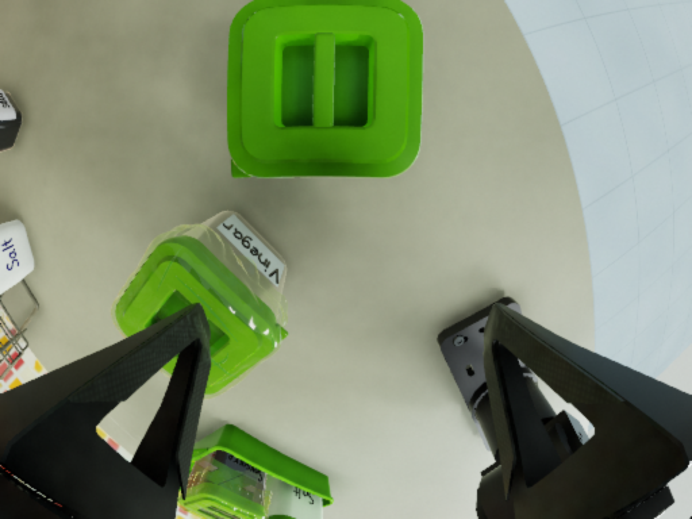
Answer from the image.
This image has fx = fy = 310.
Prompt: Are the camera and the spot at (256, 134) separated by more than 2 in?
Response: yes

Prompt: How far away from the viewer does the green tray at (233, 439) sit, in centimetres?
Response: about 25.7 cm

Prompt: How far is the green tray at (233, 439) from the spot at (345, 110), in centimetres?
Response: about 29.6 cm

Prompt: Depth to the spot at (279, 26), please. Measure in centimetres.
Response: about 8.5 cm

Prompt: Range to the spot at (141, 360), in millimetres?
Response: about 61 mm

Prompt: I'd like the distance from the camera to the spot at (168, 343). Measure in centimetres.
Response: about 7.3 cm

